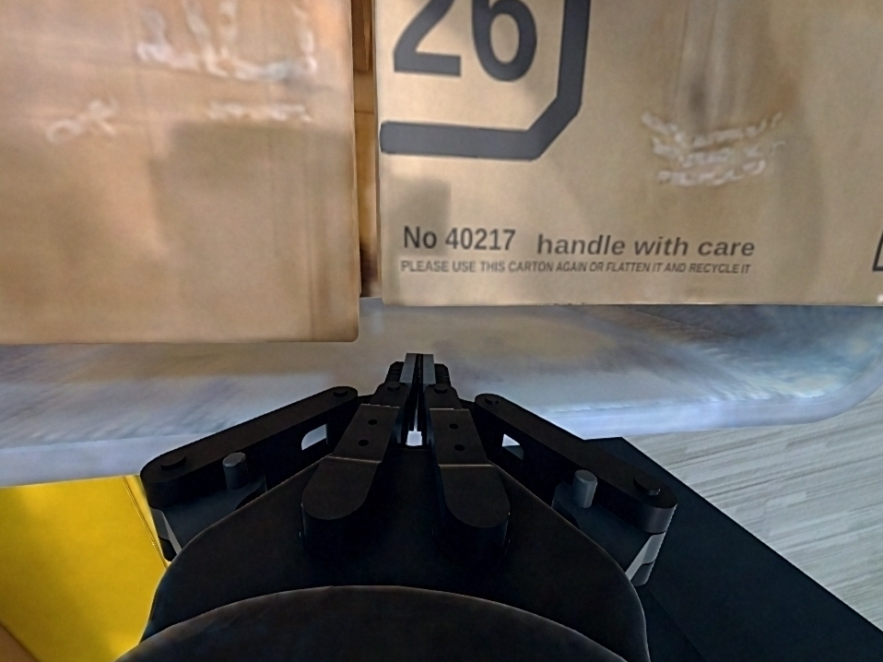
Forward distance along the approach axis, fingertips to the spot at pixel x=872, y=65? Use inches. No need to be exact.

~1 inch

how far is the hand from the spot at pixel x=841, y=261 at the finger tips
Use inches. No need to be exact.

~9 inches

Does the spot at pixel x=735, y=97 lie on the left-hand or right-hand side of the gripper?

right

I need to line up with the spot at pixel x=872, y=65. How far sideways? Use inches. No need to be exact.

8 inches right

